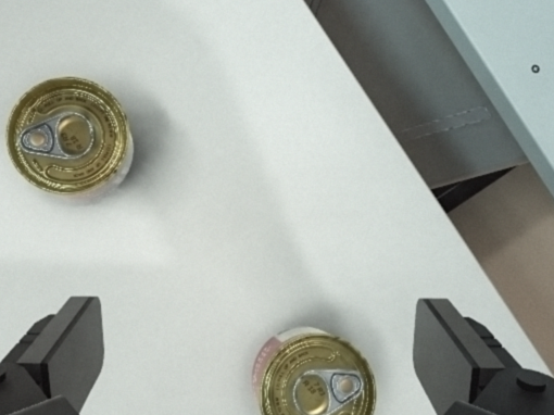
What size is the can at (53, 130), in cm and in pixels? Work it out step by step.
Physical size ≈ 5.6 cm
Edges: (9, 116), (132, 157)
Size in pixels = √((132 - 9)² + (157 - 116)²) = 130 px
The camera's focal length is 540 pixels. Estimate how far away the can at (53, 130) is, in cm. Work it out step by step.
Depth = focal length · physical size / size in pixels = 540 · 5.6 / 130 = 23.3 cm
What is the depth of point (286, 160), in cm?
28.5
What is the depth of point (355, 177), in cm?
28.8
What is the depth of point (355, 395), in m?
0.238
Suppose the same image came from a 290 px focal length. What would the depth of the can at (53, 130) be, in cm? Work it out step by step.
Depth = focal length · physical size / size in pixels = 290 · 5.6 / 130 = 12.5 cm
